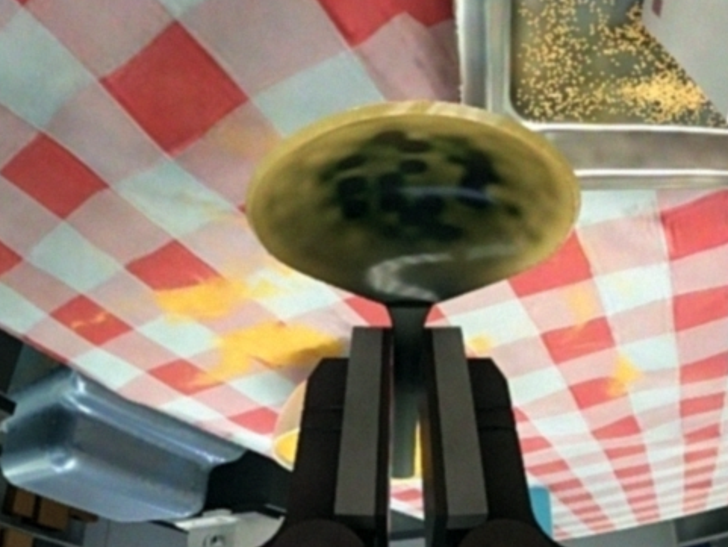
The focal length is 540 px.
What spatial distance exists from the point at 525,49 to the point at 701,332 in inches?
8.98

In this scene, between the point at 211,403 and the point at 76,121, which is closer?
the point at 76,121

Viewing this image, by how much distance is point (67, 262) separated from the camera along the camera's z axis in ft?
0.82

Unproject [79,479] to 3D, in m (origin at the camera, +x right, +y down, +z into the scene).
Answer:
(-0.308, 0.210, 0.491)

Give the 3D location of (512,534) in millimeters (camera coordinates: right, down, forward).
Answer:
(18, 31, 57)

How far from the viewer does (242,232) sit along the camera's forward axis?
23.6 centimetres

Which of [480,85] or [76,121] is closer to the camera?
[480,85]

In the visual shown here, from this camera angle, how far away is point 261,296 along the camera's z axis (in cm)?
27.1

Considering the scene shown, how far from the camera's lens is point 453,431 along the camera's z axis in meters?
0.07

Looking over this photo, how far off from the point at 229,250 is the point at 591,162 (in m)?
0.16

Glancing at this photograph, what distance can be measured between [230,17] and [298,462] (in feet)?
0.46

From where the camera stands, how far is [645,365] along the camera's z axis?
0.32 m

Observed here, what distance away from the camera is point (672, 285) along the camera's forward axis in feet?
0.83

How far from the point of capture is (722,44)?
102 millimetres

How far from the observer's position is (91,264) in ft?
0.83

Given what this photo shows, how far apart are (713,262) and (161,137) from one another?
256mm

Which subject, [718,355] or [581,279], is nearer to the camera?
[581,279]
